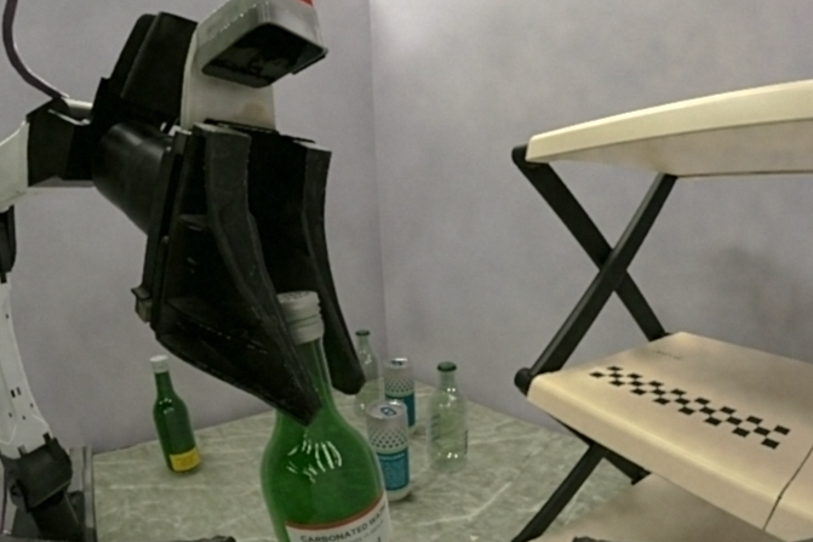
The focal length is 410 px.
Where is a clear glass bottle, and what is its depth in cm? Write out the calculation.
Pixel: (453, 434)
Edges: (426, 429), (468, 429)
Size in the image = 468 - 426 = 42 px
Physical size ~ 6.0 cm
Depth = focal length * physical size / size in the image = 410 * 6.0 / 42 = 58.6 cm
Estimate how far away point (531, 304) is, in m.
0.677
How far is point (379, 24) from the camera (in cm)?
89.3
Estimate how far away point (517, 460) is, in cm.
58.3
